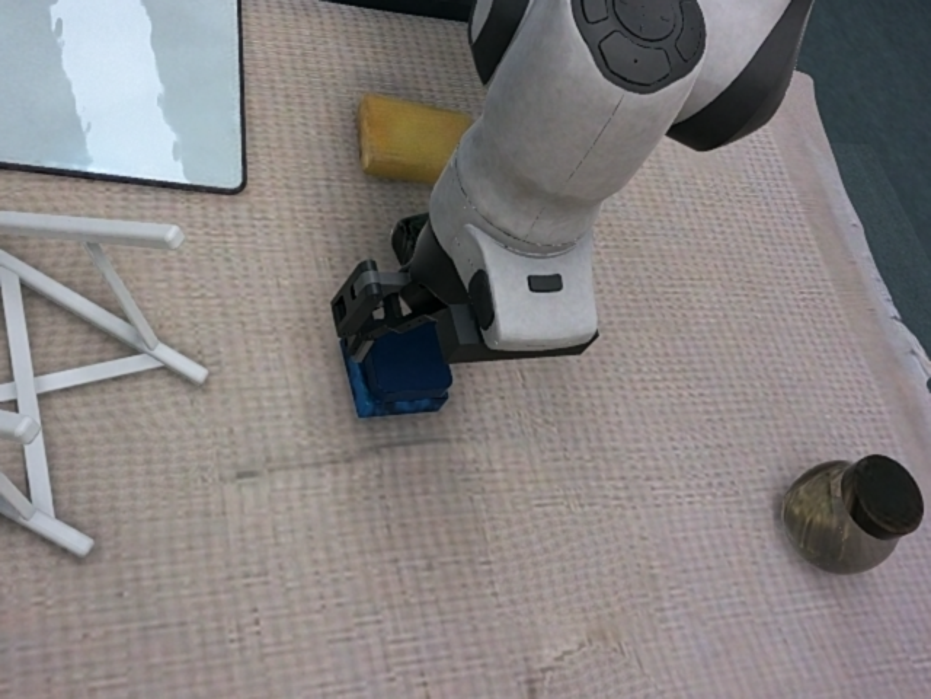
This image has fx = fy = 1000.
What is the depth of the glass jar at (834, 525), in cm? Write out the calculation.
Actual size ~ 8.8 cm
Edge pixels: (802, 472), (864, 572)
Size in the image = sqrt((864 - 802)**2 + (572 - 472)**2) = 118 px
Distance = focal length * actual size / size in the image = 1000 * 8.8 / 118 = 74.6 cm
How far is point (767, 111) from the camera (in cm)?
55.7
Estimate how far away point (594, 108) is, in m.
0.453
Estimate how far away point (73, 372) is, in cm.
67.0
